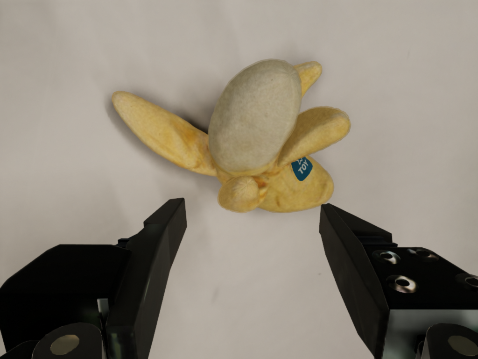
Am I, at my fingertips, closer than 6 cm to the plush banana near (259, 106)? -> Yes.
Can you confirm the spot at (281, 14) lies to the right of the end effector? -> Yes.
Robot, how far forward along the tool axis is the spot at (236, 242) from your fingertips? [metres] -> 0.089
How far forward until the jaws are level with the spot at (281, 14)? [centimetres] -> 10.1
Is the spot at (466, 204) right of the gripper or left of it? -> right
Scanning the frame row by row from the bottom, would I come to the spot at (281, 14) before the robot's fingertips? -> No.
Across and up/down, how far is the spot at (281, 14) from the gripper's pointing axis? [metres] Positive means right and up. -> 0.020, 0.080
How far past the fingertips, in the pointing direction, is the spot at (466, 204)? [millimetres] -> 187
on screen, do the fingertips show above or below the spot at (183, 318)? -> Above.
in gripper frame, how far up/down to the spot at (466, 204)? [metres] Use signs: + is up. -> -0.076
